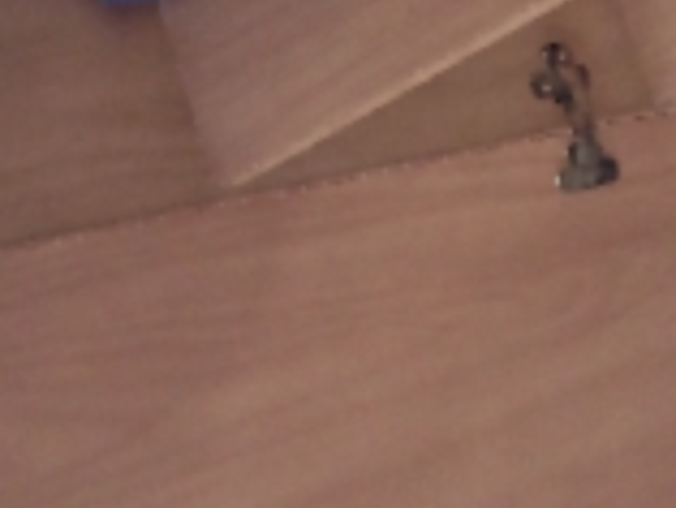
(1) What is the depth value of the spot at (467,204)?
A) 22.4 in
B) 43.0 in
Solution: B
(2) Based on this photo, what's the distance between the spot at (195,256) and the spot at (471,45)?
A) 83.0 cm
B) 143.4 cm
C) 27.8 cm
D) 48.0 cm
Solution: C
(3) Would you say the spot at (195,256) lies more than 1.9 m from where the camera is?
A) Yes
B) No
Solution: B
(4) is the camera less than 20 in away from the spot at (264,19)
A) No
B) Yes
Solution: A
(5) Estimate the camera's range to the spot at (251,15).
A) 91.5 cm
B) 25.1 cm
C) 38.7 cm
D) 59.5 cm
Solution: A
